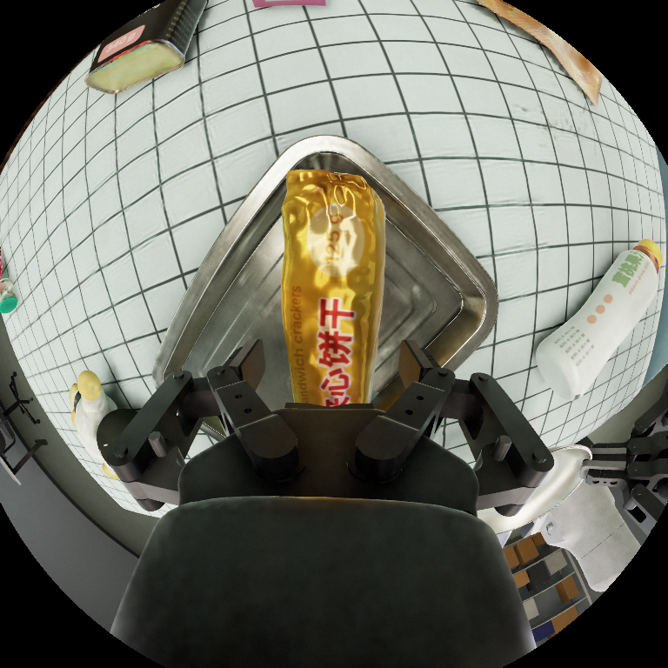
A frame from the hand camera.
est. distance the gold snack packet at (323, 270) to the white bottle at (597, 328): 22.3 centimeters
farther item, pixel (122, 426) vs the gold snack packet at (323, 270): Pixel (122, 426)
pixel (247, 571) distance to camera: 1.7 centimeters
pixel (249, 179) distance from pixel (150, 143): 10.0 centimeters
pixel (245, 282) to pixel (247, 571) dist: 17.0 centimeters
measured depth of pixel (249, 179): 14.3 centimeters
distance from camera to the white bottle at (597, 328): 13.1 centimeters
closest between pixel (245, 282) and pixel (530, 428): Pixel (530, 428)
